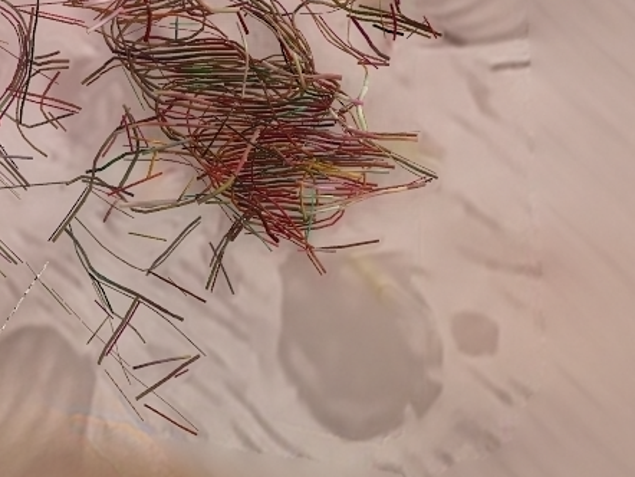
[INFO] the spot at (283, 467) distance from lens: 59.5 centimeters
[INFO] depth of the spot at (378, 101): 66.3 centimeters
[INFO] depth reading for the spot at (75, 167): 65.1 centimeters
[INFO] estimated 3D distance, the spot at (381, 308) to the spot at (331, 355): 2.2 centimeters
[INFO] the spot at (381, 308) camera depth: 62.2 centimeters
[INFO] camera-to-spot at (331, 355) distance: 61.4 centimeters
